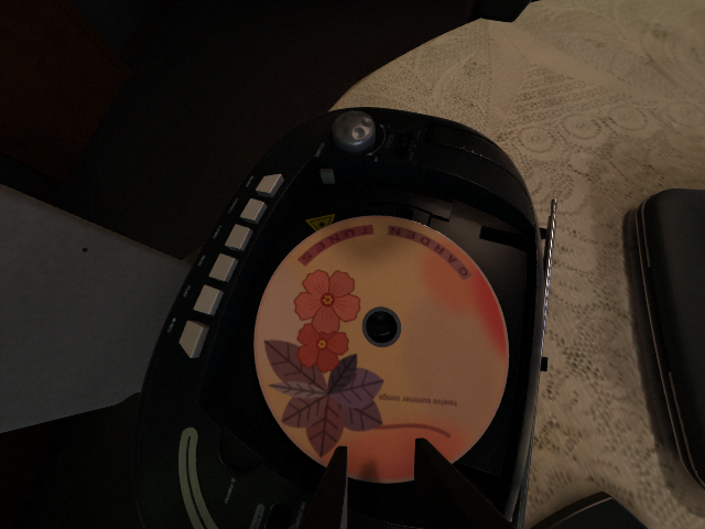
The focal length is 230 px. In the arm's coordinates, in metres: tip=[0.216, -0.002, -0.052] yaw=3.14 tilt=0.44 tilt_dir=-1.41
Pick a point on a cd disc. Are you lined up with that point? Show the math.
Cd disc: pixel (458, 323)
Spot straight below the gripper: (377, 426)
Gap right in the image ≈ 0.041 m
Gap up in the image ≈ 0.042 m
Image right, in the arm's axes = (cos(yaw), sin(yaw)) = (cos(3.14), sin(3.14)) = (-1.000, 0.002)
Image up, in the arm's axes = (-sin(yaw), cos(yaw)) = (-0.002, -1.000)
Move = gap right * image right + gap up * image up = 0.041 * (-1.000, 0.002) + 0.042 * (-0.002, -1.000) = (-0.041, -0.042) m
Target = tip + move = (0.216, -0.002) + (-0.041, -0.042) = (0.175, -0.044) m
Distance to move = sqrt((-0.041)^2 + (-0.042)^2) = 0.059 m
Lined up (within 0.02 m)? 0.059 >= 0.02, so no
